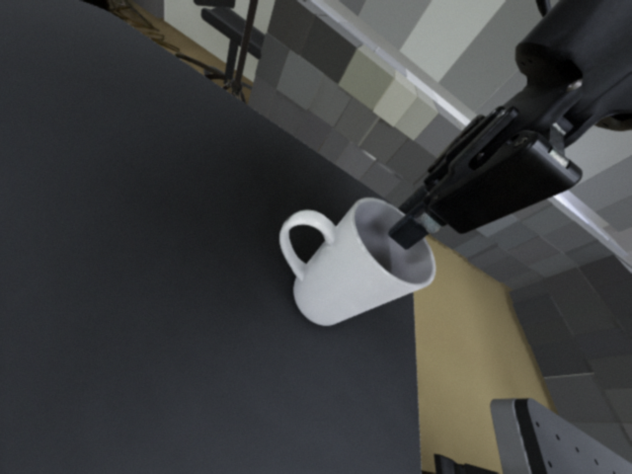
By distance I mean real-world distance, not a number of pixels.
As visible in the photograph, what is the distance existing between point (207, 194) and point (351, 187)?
0.873ft

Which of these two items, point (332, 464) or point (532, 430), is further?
point (532, 430)

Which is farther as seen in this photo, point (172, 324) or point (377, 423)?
point (377, 423)

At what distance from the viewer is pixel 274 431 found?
0.17 metres

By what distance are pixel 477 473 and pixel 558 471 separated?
73 mm

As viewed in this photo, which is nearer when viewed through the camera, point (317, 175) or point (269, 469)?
point (269, 469)

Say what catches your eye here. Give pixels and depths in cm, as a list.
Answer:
- white mug (356, 251): 15.7 cm

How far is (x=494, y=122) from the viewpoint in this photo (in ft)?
0.43

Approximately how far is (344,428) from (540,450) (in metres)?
0.19

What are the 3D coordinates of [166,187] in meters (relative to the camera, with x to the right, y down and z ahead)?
(-0.166, -0.055, 0.248)

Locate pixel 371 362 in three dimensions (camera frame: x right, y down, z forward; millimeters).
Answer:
(62, 140, 247)

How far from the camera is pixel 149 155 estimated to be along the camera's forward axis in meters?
0.26

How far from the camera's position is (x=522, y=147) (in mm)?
95

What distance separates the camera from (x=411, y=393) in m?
0.25

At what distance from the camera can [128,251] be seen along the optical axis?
19.6 cm

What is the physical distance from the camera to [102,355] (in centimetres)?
15.3

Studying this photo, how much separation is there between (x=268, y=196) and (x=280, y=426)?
25.3 cm

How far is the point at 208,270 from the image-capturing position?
220 mm
